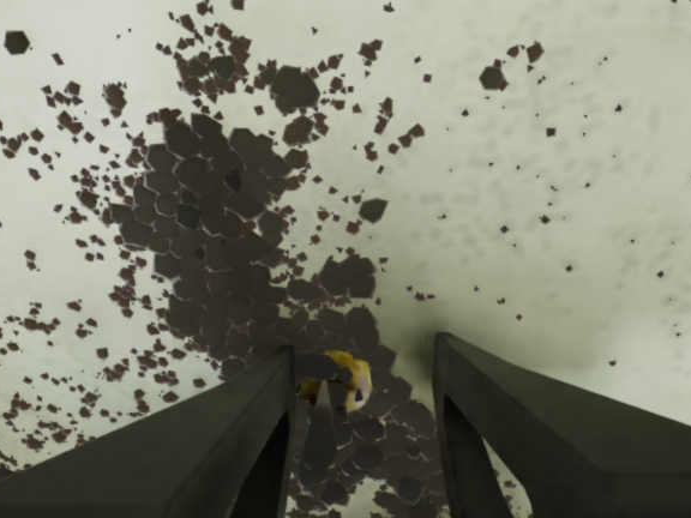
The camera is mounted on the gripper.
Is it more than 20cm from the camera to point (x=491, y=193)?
No
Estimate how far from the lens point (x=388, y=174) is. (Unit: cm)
10.9cm
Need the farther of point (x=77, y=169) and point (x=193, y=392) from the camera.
Point (x=193, y=392)
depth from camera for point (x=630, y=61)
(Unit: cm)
10.0cm
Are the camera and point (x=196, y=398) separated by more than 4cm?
Yes
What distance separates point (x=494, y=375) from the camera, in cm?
8.2cm
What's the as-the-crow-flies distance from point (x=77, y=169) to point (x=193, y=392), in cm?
5.4cm
